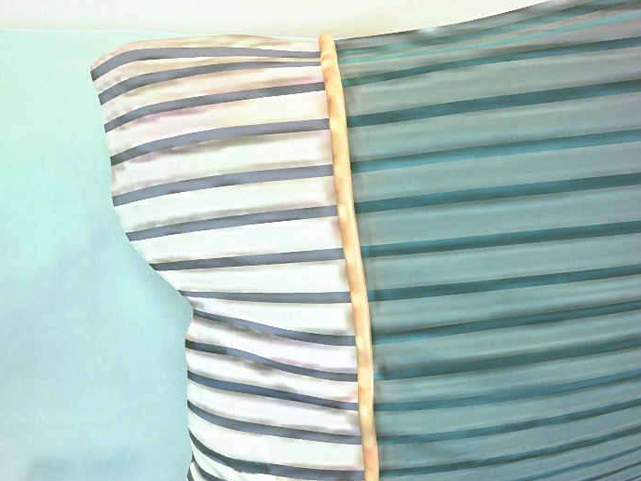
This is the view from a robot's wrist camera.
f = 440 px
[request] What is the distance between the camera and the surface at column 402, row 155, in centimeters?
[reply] 26.0 cm.
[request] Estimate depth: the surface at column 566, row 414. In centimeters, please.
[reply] 30.9 cm.
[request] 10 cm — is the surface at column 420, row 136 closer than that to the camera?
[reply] No.
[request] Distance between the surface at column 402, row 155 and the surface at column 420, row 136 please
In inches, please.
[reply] 0.6 in.
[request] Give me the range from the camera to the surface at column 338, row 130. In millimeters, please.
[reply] 257 mm.
